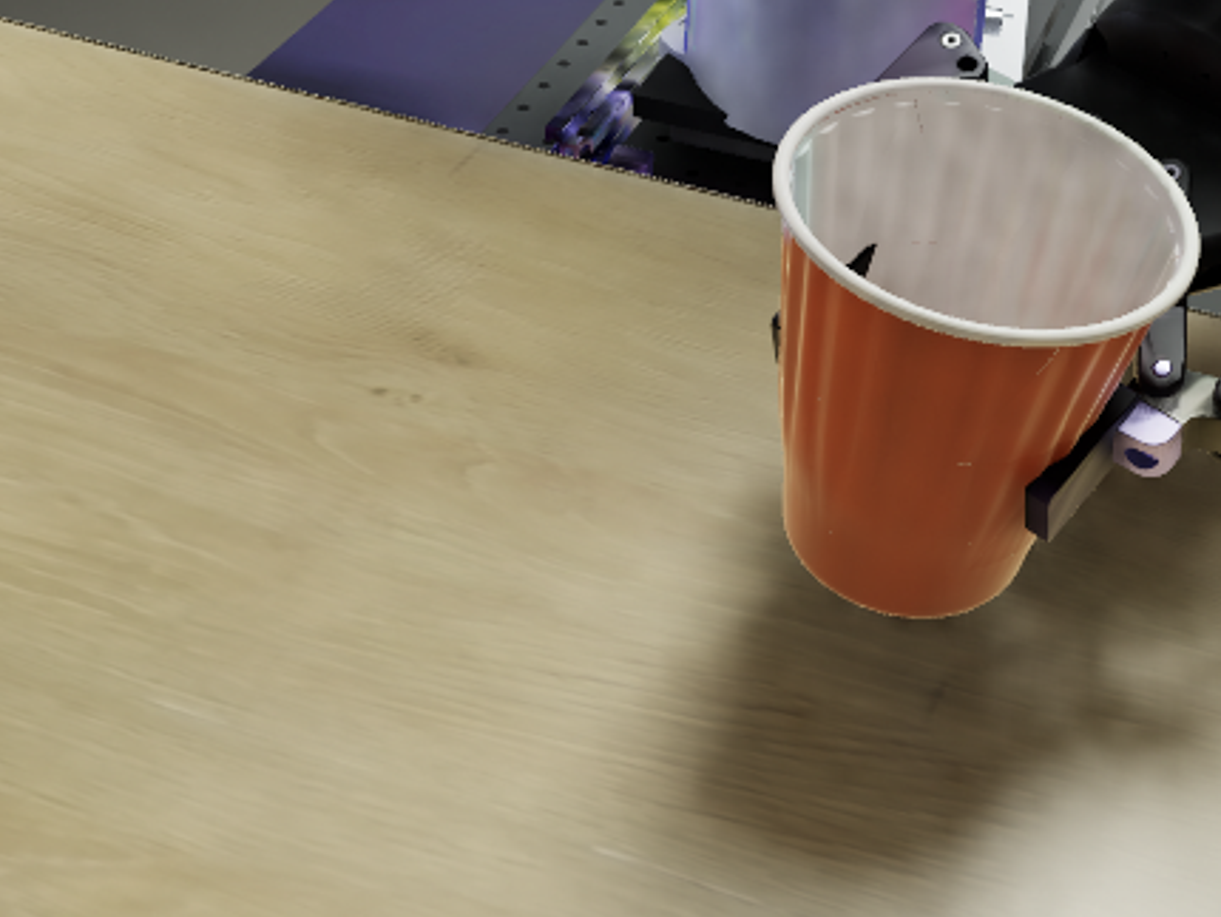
Hey, how wide's the orange cup located at <938, 393>, in cm? A rough figure will do.
=> About 8 centimetres.
Could you tell me how long the orange cup located at <938, 393> is in the real world, in cm? A rough figure will do.
=> About 13 centimetres.
